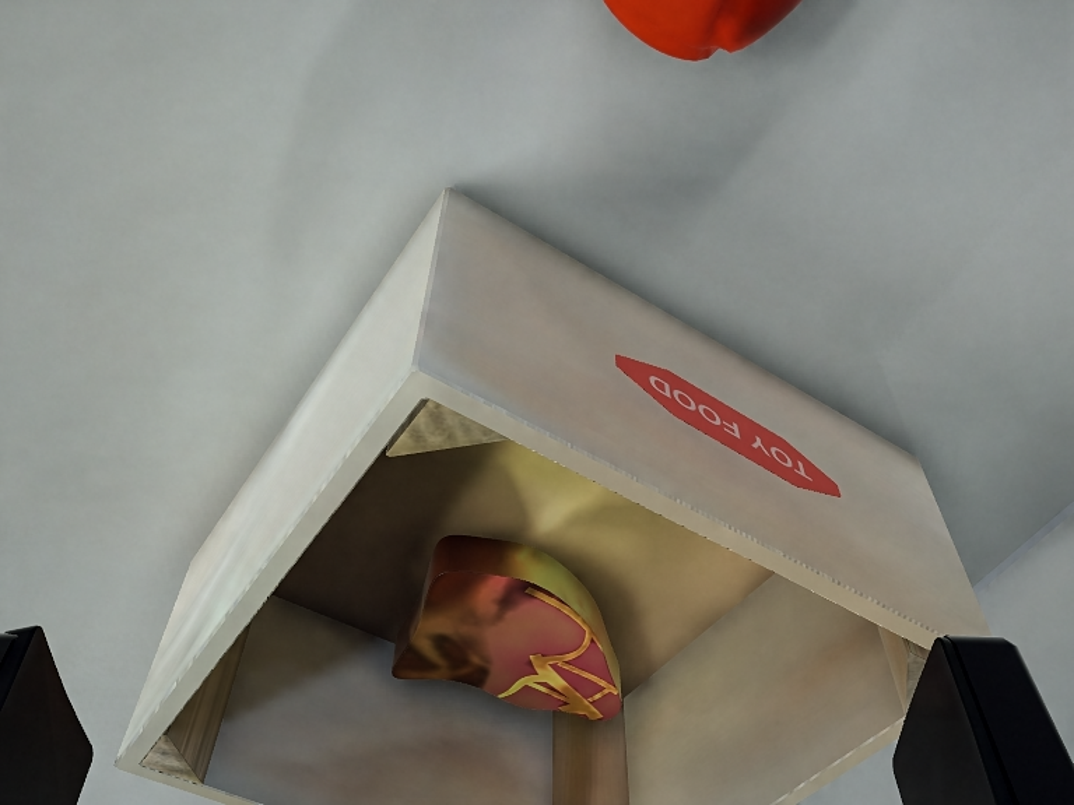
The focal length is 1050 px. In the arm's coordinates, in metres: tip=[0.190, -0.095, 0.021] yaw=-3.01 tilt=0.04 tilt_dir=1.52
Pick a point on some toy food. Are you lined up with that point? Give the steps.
Toy food: pixel (532, 632)
Spot straight below the gripper: (515, 134)
Error right in the image: about 0.003 m
Error up in the image: about -0.129 m
Image right, in the arm's axes = (cos(yaw), sin(yaw)) = (cos(-3.01), sin(-3.01)) = (-0.991, -0.131)
Image up, in the arm's axes = (-sin(yaw), cos(yaw)) = (0.131, -0.991)
Move = error right * image right + error up * image up = 0.003 * (-0.991, -0.131) + (-0.129) * (0.131, -0.991) = (-0.020, 0.127) m
Goal = tip + move = (0.190, -0.095) + (-0.020, 0.127) = (0.170, 0.032) m
Distance to move = sqrt((-0.020)^2 + 0.127^2) = 0.129 m
Lined up (within 0.02 m)? 0.129 >= 0.02, so no
